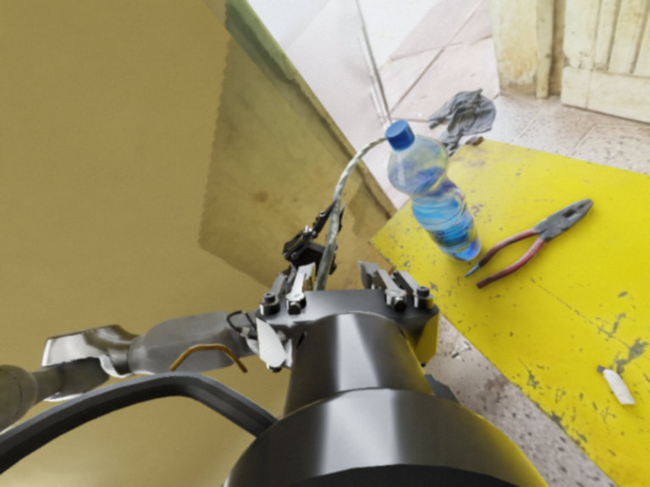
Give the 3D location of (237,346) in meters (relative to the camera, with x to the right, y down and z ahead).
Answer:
(-0.169, 0.198, 0.460)

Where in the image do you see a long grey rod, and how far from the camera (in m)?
(325, 271), 0.287 m

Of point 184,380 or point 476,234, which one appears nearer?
point 184,380

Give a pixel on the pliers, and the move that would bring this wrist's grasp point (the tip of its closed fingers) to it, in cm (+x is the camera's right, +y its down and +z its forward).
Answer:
[572, 215], offset (38.7, -6.6, 14.8)

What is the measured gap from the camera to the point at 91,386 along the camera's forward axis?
1.407 feet

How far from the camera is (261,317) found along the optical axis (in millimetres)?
115

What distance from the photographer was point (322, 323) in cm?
9.1

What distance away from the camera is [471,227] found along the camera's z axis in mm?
388

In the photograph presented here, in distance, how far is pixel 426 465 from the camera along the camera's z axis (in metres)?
0.033

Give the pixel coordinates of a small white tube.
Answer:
[612,380]

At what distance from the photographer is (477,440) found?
0.039 metres

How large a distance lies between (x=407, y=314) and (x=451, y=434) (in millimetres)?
78

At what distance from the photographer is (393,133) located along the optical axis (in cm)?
27.9

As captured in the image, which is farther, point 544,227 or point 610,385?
point 544,227

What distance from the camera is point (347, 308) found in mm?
122

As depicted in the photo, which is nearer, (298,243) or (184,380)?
(184,380)

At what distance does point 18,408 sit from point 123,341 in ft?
0.469

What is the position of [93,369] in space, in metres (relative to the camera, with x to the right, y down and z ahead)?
(-0.421, 0.229, 0.434)

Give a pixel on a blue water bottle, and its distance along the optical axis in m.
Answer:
(422, 180), 0.293 m

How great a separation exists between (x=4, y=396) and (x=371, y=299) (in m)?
0.467

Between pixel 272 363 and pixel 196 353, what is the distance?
1.319ft
